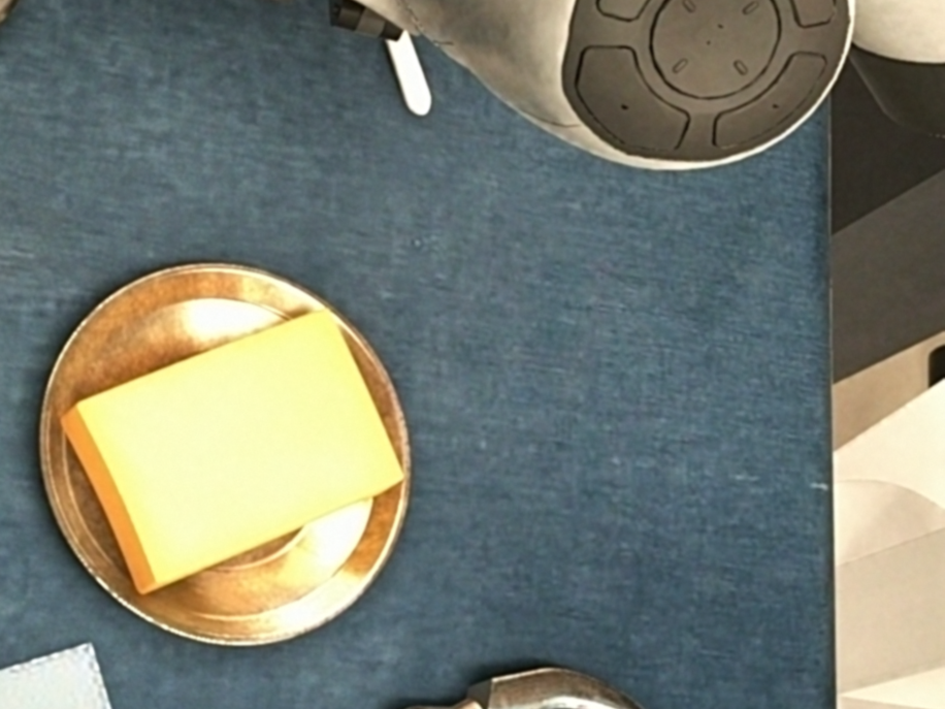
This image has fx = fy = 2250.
width across the yellow sponge: 0.069 metres
estimated depth of the white spoon: 0.887 metres
est. length of the yellow sponge: 0.104 metres
the yellow sponge camera depth: 0.769 metres
